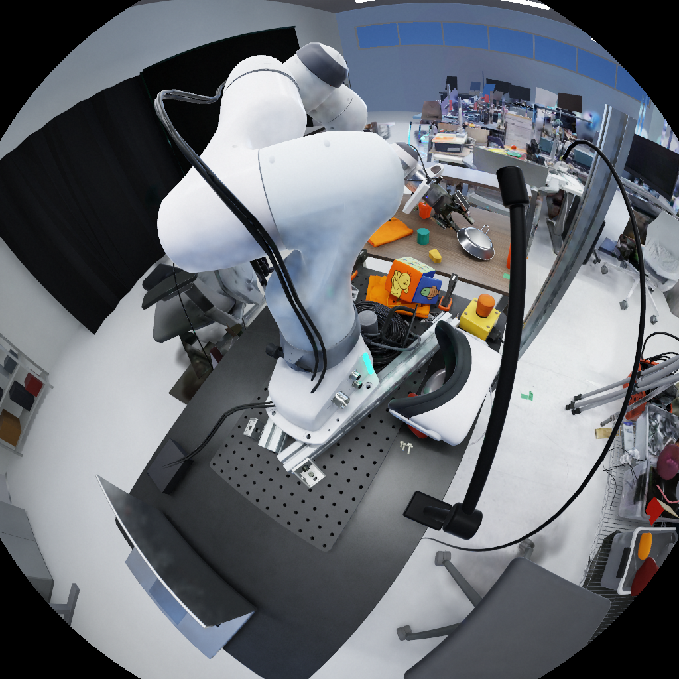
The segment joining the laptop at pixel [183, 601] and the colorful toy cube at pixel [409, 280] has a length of 27.1 inches.
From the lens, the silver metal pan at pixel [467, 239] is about 27.7 inches away.
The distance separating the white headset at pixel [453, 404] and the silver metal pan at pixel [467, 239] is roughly 22.0 inches.
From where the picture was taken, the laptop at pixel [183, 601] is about 7.2 inches away.
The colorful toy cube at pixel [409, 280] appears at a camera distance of 22.2 inches.
